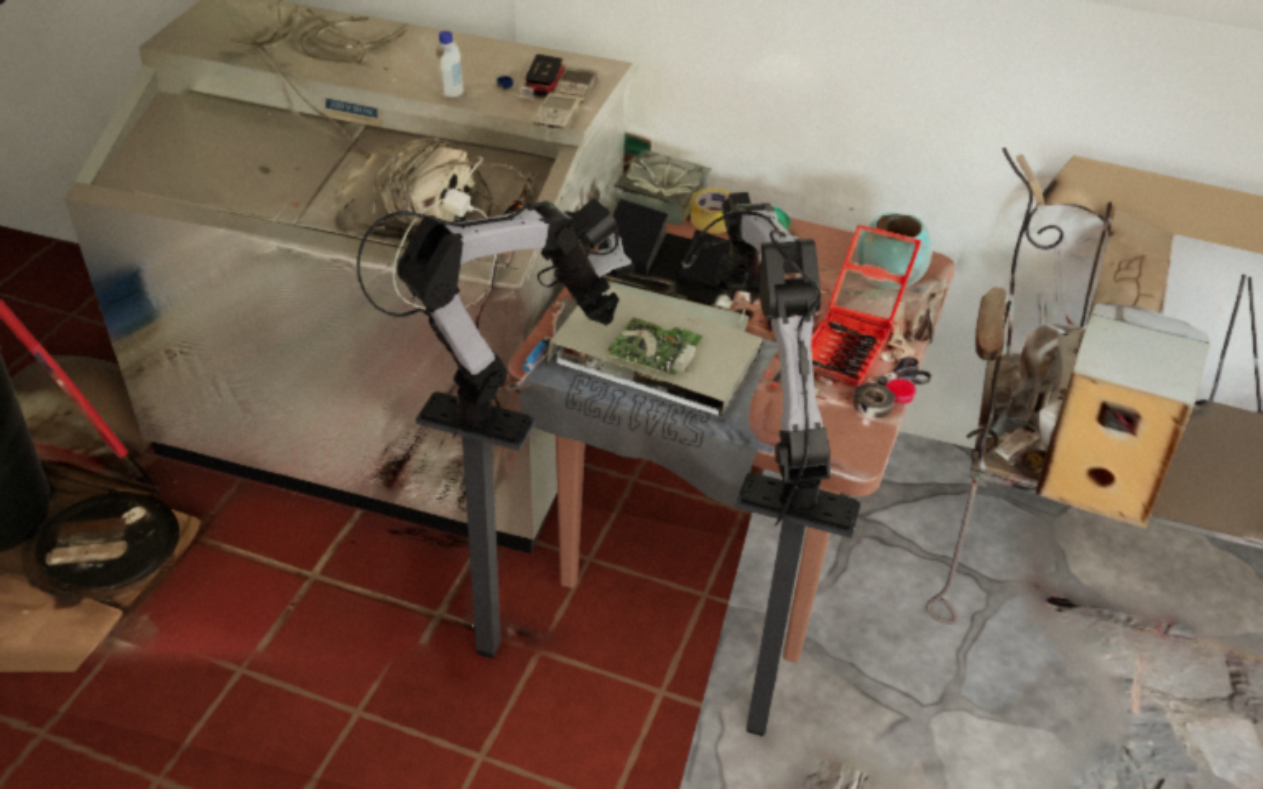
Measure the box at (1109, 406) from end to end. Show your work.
Physical span ≈ 43.0 cm
Edges: (1076, 507), (1142, 307)
Span in pixels = sqrt((1142 - 1076)^2 + (507 - 307)^2) = 211 px
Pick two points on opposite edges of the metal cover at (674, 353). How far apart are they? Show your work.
Physical span ≈ 37.6 cm
Edges: (565, 320), (744, 374)
Span in pixels = sqrt((744 - 565)^2 + (374 - 320)^2) = 187 px
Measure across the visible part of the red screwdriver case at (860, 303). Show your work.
Physical span ≈ 13.6 cm
Edges: (833, 292), (894, 317)
Span in pixels = sqrt((894 - 833)^2 + (317 - 292)^2) = 66 px
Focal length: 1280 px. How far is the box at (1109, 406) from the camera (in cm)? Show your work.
Depth = focal length * physical span / span in pixels = 1280 * 43.0 / 211 = 260.9 cm
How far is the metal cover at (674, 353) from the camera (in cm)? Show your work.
Depth = focal length * physical span / span in pixels = 1280 * 37.6 / 187 = 257.4 cm
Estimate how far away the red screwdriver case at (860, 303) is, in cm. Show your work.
Depth = focal length * physical span / span in pixels = 1280 * 13.6 / 66 = 263.8 cm
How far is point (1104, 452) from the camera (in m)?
2.55
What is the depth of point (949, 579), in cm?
291.8
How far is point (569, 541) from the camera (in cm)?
290.5
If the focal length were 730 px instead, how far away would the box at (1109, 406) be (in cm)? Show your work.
Depth = focal length * physical span / span in pixels = 730 * 43.0 / 211 = 148.8 cm
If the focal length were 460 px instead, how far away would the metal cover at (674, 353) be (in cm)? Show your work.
Depth = focal length * physical span / span in pixels = 460 * 37.6 / 187 = 92.5 cm
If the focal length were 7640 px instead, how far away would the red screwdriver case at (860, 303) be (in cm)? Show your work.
Depth = focal length * physical span / span in pixels = 7640 * 13.6 / 66 = 1574.3 cm
